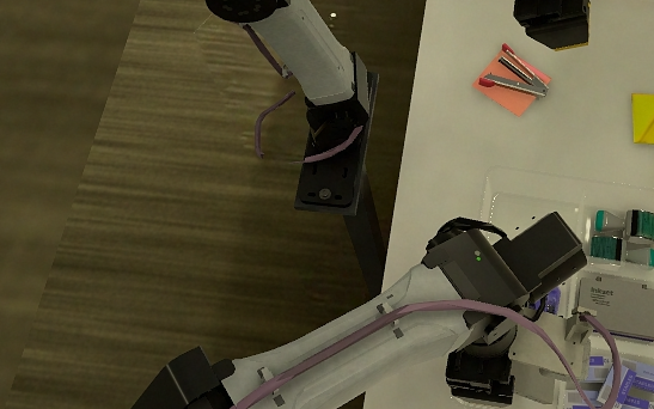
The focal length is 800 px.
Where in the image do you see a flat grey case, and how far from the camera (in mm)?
(635,298), 927 mm

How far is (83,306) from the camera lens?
6.492ft

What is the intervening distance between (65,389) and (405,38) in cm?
119.0

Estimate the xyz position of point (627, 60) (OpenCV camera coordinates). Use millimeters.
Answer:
(423, -203, 1078)

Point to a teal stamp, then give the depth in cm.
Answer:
(646,231), 95.7 cm

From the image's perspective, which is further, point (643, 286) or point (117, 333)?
point (117, 333)

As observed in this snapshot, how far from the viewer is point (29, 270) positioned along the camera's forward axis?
6.671 feet

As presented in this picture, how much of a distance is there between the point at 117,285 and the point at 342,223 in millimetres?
549

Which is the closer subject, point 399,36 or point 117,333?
point 117,333

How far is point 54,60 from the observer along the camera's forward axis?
2258mm

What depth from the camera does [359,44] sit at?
2147 millimetres

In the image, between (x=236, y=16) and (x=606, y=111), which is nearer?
(x=236, y=16)

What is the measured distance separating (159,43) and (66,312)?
751mm

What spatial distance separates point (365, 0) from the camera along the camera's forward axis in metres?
2.198

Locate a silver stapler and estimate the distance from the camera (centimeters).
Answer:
[533, 86], 106.7 centimeters

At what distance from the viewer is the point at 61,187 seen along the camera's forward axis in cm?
210.7

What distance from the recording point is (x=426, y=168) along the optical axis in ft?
3.478

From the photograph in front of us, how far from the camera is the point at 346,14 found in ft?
7.181

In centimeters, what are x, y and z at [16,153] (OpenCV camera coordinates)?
(-78.9, -13.5, 216.2)

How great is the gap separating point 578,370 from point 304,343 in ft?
1.039
